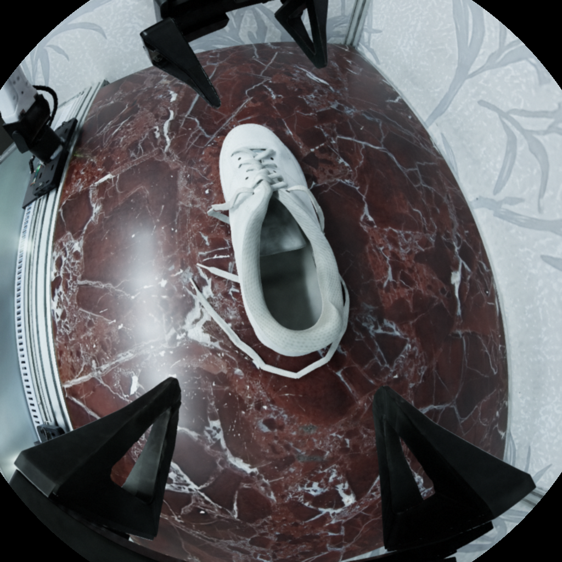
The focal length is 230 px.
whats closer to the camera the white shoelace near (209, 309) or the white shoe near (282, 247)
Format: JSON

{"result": "white shoe"}

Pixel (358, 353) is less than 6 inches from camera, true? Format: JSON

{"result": false}

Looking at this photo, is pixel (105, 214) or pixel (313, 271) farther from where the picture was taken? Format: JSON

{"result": "pixel (105, 214)"}

